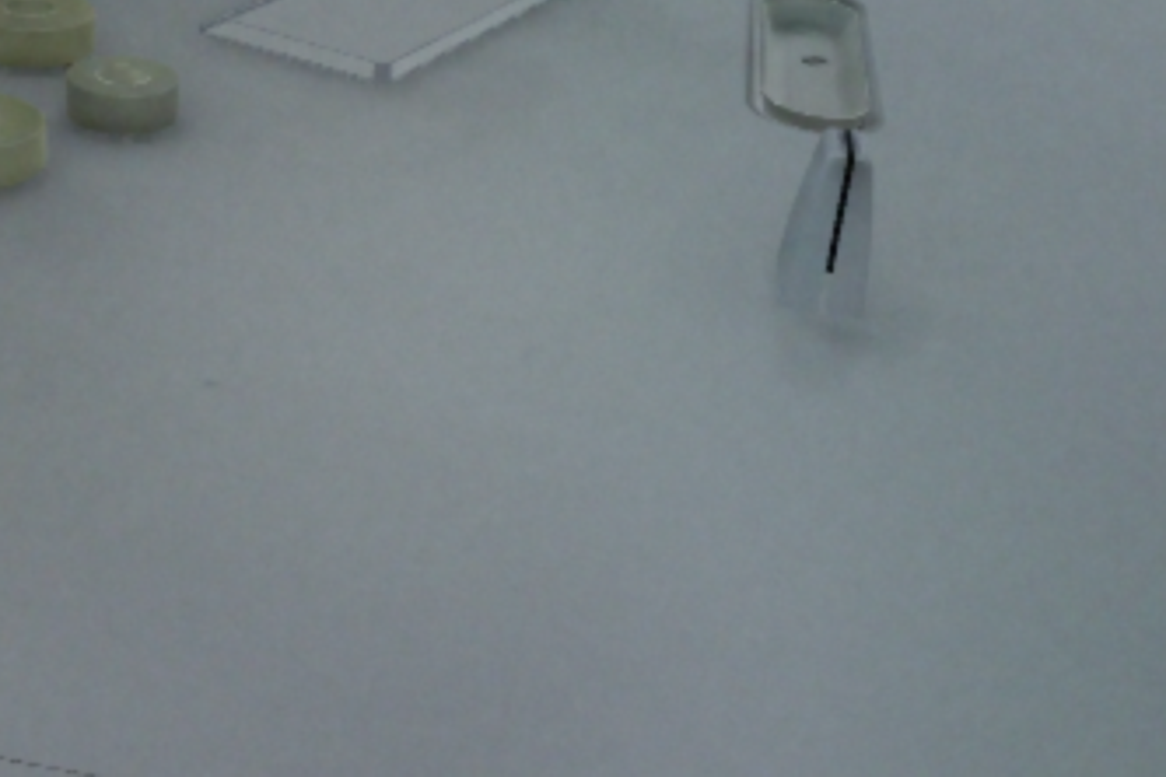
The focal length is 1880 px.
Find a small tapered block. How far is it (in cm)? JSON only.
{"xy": [831, 246], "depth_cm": 67.9}
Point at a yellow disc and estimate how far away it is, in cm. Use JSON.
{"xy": [61, 33], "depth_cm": 82.6}
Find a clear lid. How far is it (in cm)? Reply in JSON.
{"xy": [439, 5], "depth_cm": 95.9}
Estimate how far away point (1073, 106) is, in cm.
92.2
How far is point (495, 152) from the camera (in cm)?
79.6
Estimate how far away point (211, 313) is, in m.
0.64
